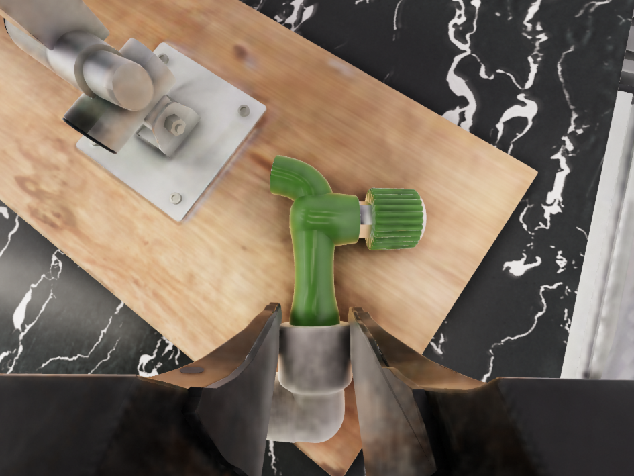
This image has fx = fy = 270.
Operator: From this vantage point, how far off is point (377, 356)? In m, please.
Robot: The estimated depth of point (377, 356) from the camera is 0.085 m.
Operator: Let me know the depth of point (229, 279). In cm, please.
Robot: Point (229, 279) lies at roughly 17.1 cm from the camera.
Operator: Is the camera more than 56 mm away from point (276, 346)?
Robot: Yes.
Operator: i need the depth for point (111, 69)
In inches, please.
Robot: The camera is separated from point (111, 69) by 4.8 in.
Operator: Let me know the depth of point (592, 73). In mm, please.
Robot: Point (592, 73) sits 197 mm from the camera.
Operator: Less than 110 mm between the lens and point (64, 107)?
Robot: No.
